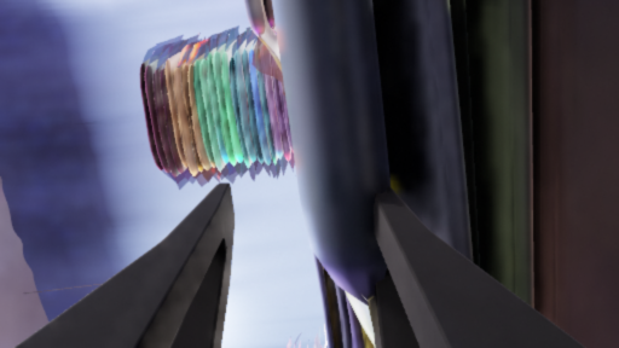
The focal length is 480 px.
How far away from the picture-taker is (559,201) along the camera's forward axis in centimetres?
11.5

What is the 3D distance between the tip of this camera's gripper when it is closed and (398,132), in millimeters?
33

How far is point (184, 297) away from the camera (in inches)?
3.39

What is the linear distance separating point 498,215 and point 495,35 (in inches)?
1.74

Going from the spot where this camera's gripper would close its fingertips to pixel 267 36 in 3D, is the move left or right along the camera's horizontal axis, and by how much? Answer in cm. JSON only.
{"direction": "left", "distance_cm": 4.9}

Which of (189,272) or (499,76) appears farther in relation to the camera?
(499,76)

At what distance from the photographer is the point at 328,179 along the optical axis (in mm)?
110

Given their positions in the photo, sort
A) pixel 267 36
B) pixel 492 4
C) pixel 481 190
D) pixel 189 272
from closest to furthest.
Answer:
pixel 189 272 → pixel 492 4 → pixel 481 190 → pixel 267 36

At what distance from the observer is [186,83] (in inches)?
37.93

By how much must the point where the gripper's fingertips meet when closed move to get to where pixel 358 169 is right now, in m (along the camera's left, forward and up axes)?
(-0.014, -0.022, 0.007)

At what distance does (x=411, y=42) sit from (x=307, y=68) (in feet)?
0.088

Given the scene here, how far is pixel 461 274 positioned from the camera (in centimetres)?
7.7

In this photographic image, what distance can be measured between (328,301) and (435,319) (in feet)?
1.953

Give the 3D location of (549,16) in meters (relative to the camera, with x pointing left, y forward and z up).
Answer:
(-0.052, 0.105, 0.034)

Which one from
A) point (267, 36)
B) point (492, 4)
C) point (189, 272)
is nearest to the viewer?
point (189, 272)

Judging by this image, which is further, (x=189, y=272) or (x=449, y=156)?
(x=449, y=156)

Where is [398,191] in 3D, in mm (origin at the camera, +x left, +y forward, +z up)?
(-27, 144, -5)

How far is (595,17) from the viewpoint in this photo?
103 mm

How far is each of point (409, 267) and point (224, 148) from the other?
3.071 ft

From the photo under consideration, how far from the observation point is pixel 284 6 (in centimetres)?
10.9

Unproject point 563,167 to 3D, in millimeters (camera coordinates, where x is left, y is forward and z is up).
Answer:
(-60, 113, 2)

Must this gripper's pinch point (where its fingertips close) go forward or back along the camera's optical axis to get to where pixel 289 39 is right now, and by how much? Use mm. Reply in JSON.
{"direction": "back", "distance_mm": 19}

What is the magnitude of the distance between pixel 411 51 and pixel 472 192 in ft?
0.136

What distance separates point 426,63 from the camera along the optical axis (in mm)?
110

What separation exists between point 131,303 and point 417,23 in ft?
0.274

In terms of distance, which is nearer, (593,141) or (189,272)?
(189,272)

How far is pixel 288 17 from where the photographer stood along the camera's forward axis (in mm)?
109
